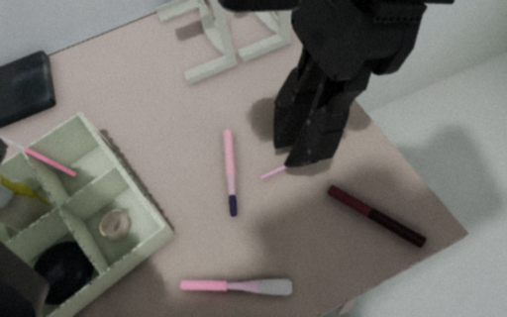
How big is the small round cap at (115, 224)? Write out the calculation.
Physical span ≈ 3.3 cm
Endpoints: (100, 224), (131, 224)
Span in the image = 131 - 100 = 31 px
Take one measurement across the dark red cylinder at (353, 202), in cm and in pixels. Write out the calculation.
Physical span ≈ 4.7 cm
Endpoints: (328, 188), (370, 212)
Span in the image = sqrt((370 - 328)^2 + (212 - 188)^2) = 48 px
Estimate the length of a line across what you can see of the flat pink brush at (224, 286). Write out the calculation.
Physical span ≈ 10.8 cm
Endpoints: (180, 286), (292, 286)
Span in the image = 292 - 180 = 112 px
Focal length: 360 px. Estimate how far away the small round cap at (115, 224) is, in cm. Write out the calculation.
Distance from the camera = focal length * physical span / span in the image = 360 * 3.3 / 31 = 38.3 cm
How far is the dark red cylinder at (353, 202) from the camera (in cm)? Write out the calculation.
Distance from the camera = focal length * physical span / span in the image = 360 * 4.7 / 48 = 35.2 cm
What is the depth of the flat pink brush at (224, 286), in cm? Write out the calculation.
Distance from the camera = focal length * physical span / span in the image = 360 * 10.8 / 112 = 34.7 cm
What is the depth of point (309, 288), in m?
0.347
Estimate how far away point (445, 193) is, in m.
0.988
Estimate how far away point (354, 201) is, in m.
0.370
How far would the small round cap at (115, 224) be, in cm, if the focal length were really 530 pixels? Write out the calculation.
Distance from the camera = focal length * physical span / span in the image = 530 * 3.3 / 31 = 56.4 cm
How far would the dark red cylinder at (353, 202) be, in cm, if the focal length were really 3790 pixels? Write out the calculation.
Distance from the camera = focal length * physical span / span in the image = 3790 * 4.7 / 48 = 371.1 cm
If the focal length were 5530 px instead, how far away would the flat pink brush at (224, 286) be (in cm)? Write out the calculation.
Distance from the camera = focal length * physical span / span in the image = 5530 * 10.8 / 112 = 533.3 cm
